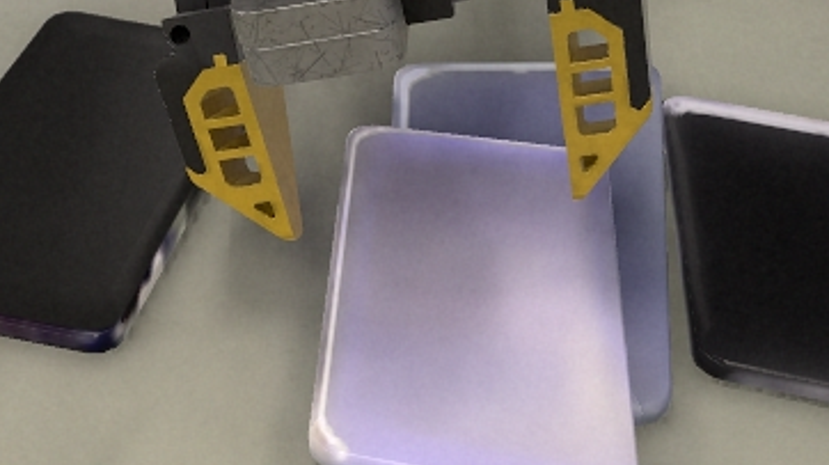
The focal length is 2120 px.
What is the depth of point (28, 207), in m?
0.71
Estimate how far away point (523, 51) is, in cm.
78.2
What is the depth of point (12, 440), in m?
0.63
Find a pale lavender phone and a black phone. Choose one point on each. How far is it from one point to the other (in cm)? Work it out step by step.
Pale lavender phone: pixel (461, 372), depth ≈ 62.7 cm
Black phone: pixel (754, 198), depth ≈ 69.7 cm
Gap in the image plane ≈ 11.8 cm
Depth gap = 69.7 − 62.7 = 7.0 cm
Total distance = √(gap in the image plane² + depth gap²) = √(11.8² + 7.0²) = 13.7 cm
